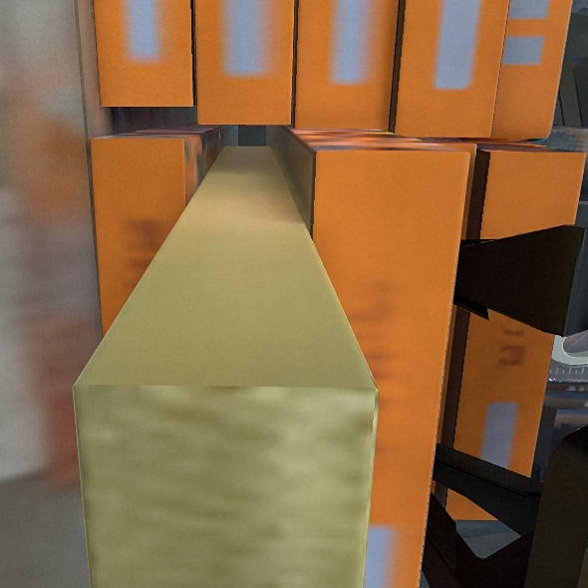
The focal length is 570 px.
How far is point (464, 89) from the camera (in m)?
0.169
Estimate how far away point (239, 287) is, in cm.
7.1
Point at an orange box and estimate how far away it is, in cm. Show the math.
Pixel: (258, 42)
Endpoints: (194, 42), (294, 42)
Size in the image = 294 − 194 = 100 px
True size ≈ 3.0 cm
Distance = focal length × true size / size in the image = 570 × 3.0 / 100 = 17.1 cm
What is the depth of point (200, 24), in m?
0.169
